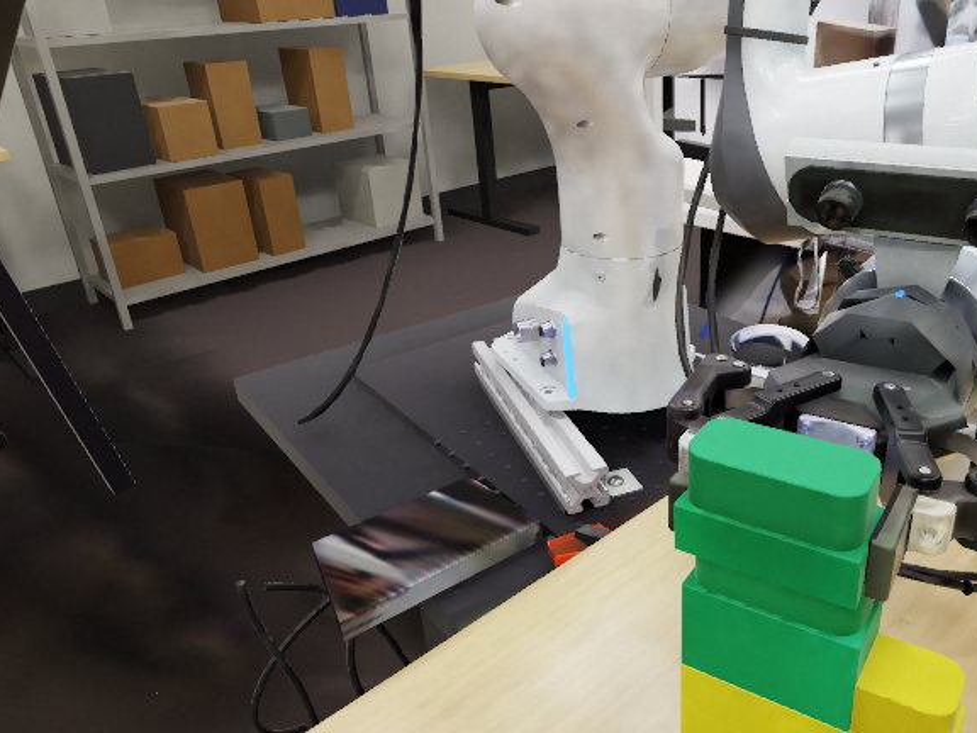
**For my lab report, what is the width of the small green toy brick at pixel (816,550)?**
59 millimetres

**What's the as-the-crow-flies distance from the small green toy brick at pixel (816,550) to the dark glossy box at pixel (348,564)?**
479 millimetres

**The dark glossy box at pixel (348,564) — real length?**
165 millimetres

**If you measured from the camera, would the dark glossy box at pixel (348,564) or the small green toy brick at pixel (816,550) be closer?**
The small green toy brick

